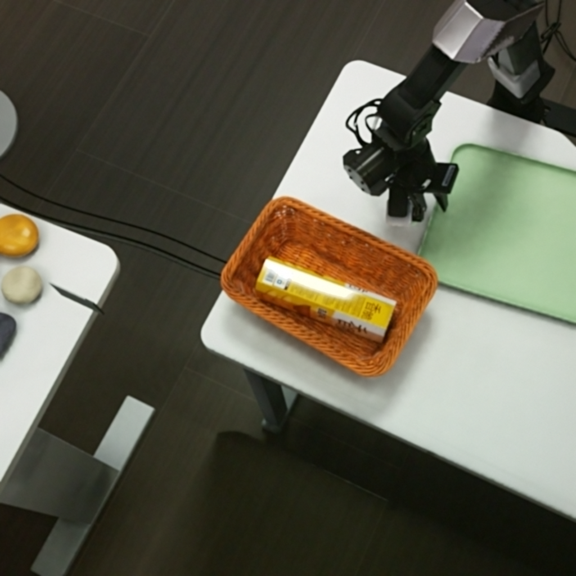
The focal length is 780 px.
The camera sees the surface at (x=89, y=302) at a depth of 98 cm.
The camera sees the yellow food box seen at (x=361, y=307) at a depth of 117 cm.
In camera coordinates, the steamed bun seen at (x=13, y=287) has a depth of 125 cm.
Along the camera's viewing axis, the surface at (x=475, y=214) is 129 cm out.
